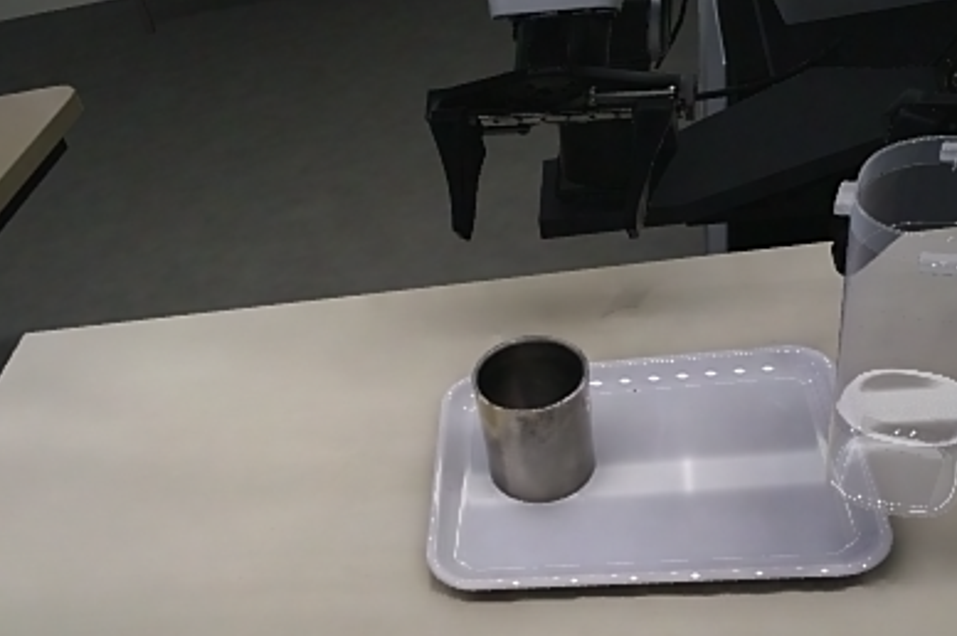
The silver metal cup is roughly 2.6 inches across.
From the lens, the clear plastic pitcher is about 17.5 inches away.
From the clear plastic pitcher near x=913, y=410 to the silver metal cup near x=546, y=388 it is 9.5 inches.
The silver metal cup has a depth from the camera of 25.4 inches.
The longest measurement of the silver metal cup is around 4.1 inches.
